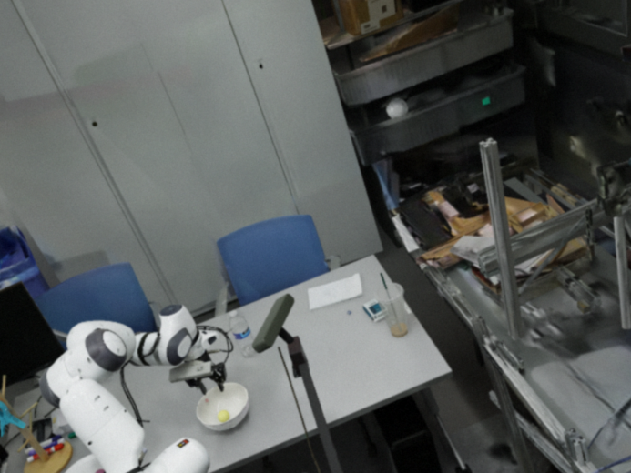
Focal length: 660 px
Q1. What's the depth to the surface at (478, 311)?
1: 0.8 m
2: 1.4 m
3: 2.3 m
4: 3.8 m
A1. 3

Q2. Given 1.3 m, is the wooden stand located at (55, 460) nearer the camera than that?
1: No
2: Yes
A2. 1

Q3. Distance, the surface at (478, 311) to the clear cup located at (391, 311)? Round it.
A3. 0.3 m

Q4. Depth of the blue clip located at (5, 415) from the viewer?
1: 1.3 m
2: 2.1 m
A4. 2

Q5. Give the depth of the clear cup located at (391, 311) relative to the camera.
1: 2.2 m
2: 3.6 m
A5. 1

